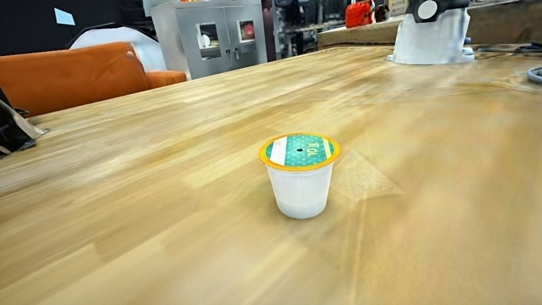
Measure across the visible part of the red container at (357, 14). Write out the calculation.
Physical size ≈ 11.6 cm
Edge pixels: (345, 14), (374, 14)
Size in pixels = 374 − 345 = 29 px
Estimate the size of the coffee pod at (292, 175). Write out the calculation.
Physical size ≈ 5.7 cm
Edge pixels: (283, 212), (304, 132)
Size in pixels = √((304 − 283)² + (212 − 132)²) = 83 px
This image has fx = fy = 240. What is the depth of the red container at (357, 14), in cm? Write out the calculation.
Depth = focal length × physical size / size in pixels = 240 × 11.6 / 29 = 96.0 cm
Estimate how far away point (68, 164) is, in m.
0.269
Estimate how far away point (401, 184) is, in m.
0.179
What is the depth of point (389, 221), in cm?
14.9
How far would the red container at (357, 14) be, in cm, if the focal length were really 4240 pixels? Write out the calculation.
Depth = focal length × physical size / size in pixels = 4240 × 11.6 / 29 = 1696.0 cm
